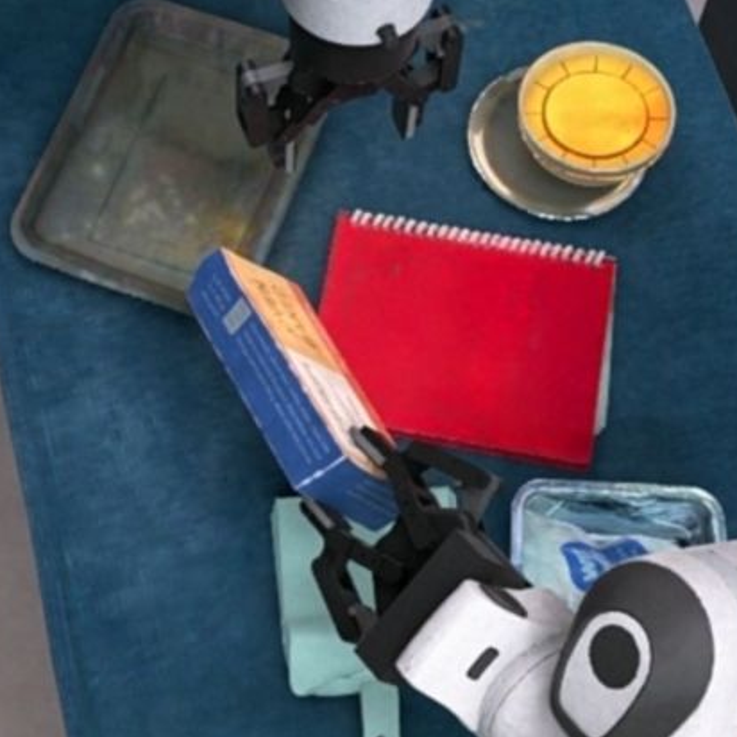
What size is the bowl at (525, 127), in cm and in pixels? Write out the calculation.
True size ≈ 11.9 cm
Opposite edges: (519, 113), (676, 113)
Apparent size = 676 - 519 = 157 px
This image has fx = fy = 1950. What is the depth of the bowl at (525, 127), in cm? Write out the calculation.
Distance = focal length * true size / apparent size = 1950 * 11.9 / 157 = 147.8 cm
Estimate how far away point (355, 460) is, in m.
1.181
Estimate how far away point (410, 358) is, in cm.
141.0
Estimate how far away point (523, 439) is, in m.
1.381
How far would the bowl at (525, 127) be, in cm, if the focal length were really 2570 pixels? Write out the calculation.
Distance = focal length * true size / apparent size = 2570 * 11.9 / 157 = 194.8 cm
